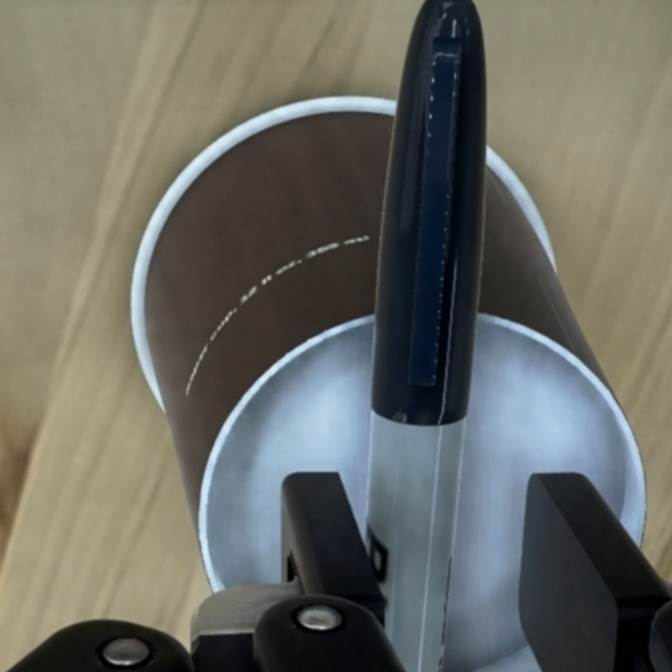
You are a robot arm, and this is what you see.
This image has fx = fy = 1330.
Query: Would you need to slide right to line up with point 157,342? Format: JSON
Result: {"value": false}
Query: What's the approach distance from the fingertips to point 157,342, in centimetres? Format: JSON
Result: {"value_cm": 8.2}
